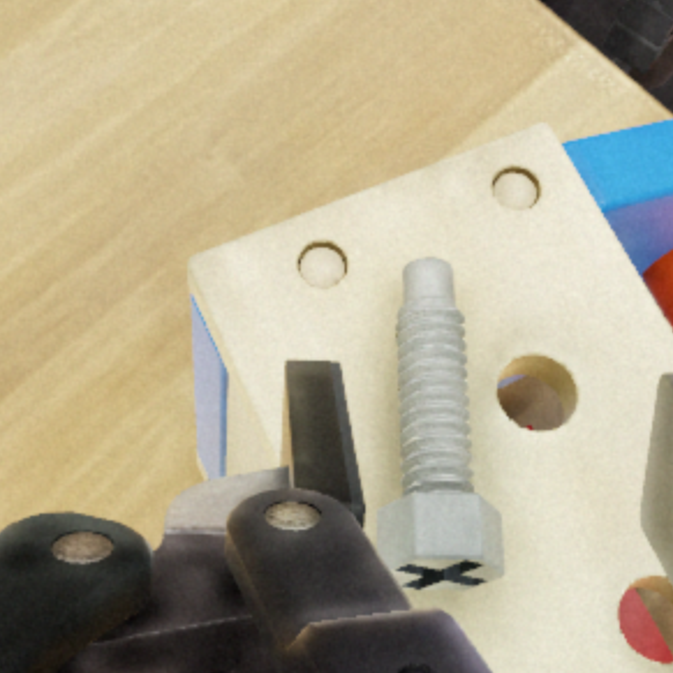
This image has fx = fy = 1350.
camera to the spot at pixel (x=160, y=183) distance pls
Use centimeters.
Maybe 36.7 cm.
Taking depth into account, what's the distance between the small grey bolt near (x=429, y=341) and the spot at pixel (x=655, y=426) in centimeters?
About 5.3 cm apart.
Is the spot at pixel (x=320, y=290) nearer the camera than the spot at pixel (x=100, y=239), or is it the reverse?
The closer one is the spot at pixel (x=320, y=290).
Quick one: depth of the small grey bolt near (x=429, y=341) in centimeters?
The camera is 21.3 cm from the small grey bolt near (x=429, y=341).
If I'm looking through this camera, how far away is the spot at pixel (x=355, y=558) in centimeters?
Depth: 11.4 cm.
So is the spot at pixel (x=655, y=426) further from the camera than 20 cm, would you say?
nope
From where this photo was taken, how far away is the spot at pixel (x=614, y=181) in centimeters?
Depth: 25.2 cm.
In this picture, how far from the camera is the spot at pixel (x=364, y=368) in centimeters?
That's 22.2 cm.
